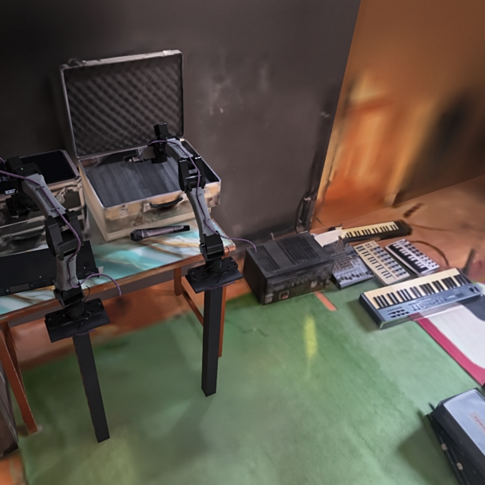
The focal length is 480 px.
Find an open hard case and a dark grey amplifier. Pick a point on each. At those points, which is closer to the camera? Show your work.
Open hard case: pixel (145, 85), depth ≈ 207.8 cm
Dark grey amplifier: pixel (296, 269), depth ≈ 275.4 cm
Comparison: 207.8 < 275.4
Closer to the camera: open hard case
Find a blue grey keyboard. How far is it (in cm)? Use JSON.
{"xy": [394, 298], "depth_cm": 285.6}
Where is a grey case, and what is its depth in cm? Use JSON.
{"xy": [482, 419], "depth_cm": 220.2}
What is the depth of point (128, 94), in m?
2.067
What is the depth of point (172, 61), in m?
2.065
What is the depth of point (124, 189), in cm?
204.6
